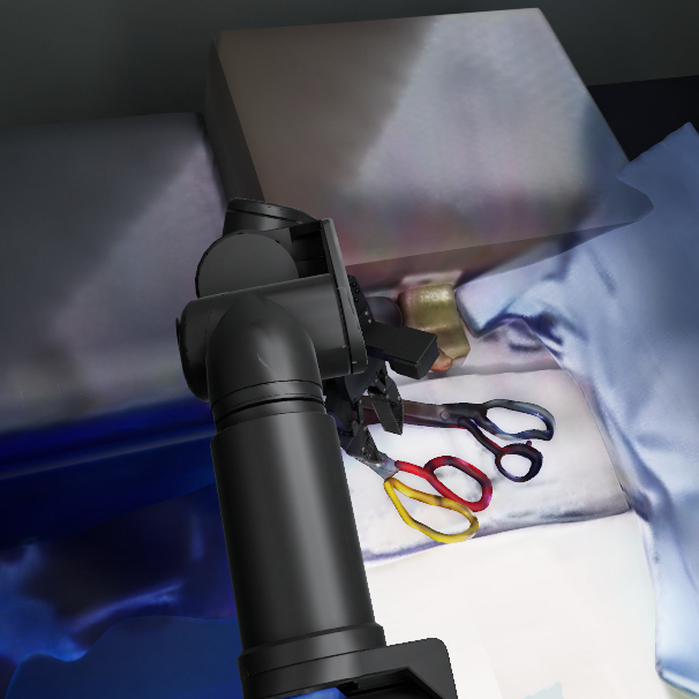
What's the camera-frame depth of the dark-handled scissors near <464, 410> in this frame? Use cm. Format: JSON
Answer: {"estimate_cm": 133}
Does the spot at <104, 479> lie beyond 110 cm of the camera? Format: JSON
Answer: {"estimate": true}
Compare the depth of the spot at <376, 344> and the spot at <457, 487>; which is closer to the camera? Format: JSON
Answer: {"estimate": "spot at <376, 344>"}
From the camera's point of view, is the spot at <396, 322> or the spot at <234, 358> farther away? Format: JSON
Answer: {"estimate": "spot at <396, 322>"}
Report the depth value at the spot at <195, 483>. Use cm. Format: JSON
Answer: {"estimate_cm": 156}
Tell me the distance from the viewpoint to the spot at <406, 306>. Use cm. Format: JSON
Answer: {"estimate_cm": 138}
